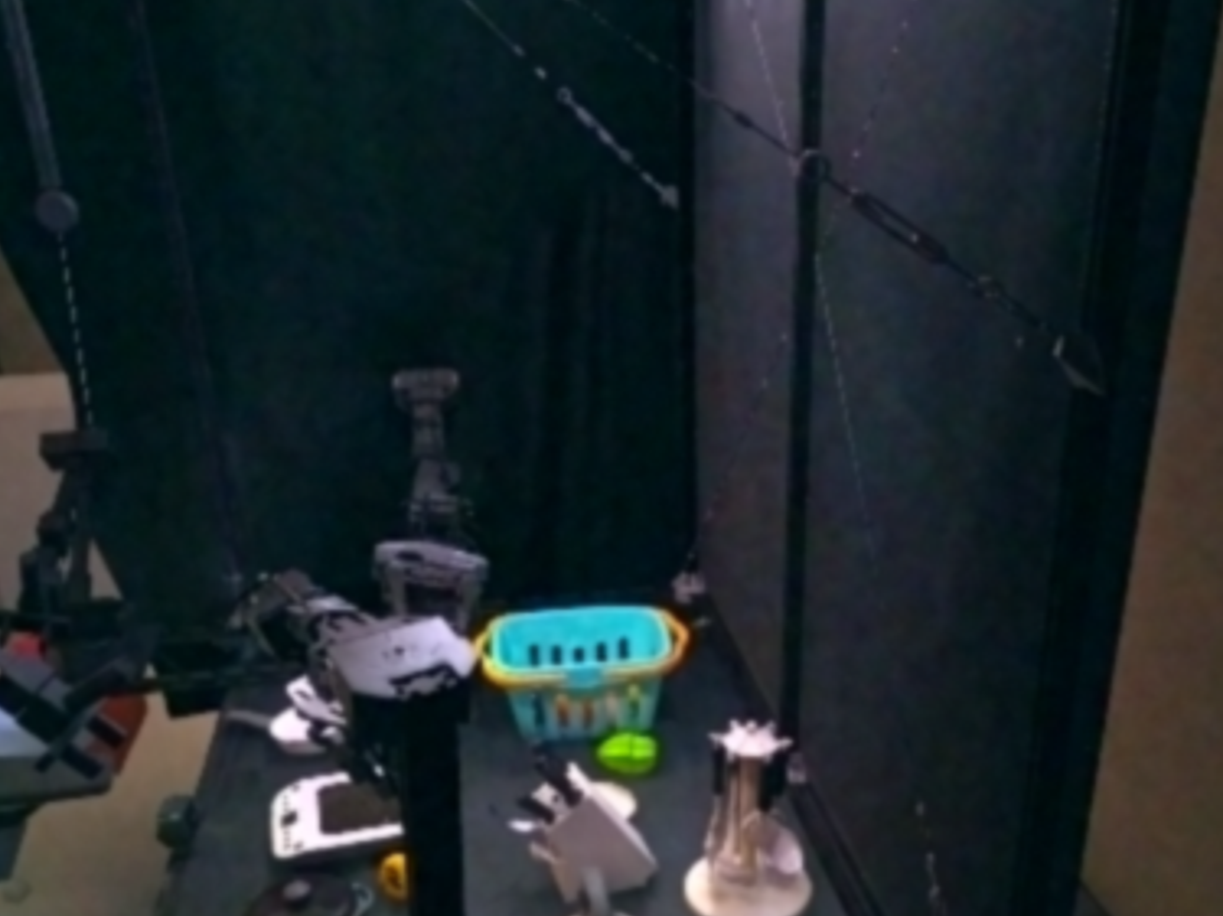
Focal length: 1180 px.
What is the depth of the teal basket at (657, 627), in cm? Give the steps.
Actual size ~ 23.5 cm
Edges: (492, 680), (674, 665)
Size in pixels = sqrt((674 - 492)**2 + (680 - 665)**2) = 183 px
Depth = focal length * actual size / size in pixels = 1180 * 23.5 / 183 = 151.5 cm
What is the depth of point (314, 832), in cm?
137.3
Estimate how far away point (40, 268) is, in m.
1.717
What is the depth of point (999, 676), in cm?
89.9
